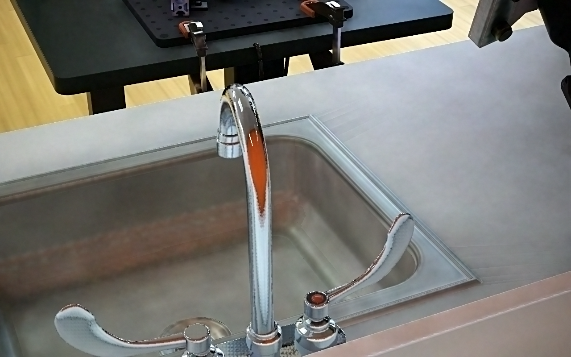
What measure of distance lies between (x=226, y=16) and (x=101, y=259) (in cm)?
45.0

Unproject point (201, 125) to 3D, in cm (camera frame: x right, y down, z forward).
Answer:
(-10.2, -6.5, 113.1)

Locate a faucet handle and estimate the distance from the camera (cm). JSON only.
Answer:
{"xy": [79, 335], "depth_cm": 68.3}

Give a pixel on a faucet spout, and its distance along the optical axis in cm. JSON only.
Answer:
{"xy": [243, 113], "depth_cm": 64.9}

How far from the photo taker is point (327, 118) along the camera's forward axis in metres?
1.146

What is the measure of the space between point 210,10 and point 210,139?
0.331 m

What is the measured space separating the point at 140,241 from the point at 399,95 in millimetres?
381

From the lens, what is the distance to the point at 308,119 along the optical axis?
1.141 m

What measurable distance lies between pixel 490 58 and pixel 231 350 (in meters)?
0.702

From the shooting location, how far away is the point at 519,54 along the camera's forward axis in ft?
4.276

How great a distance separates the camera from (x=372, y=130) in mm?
1118

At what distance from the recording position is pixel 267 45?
4.256 feet

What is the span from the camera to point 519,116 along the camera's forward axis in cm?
114.8

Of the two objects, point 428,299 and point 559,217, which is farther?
point 559,217

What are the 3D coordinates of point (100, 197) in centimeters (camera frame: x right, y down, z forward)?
(-20.7, 2.1, 104.3)

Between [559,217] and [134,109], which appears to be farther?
[134,109]

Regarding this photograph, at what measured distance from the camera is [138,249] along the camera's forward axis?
1.076 metres

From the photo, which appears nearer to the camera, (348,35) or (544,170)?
(544,170)

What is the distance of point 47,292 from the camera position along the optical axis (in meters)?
1.031
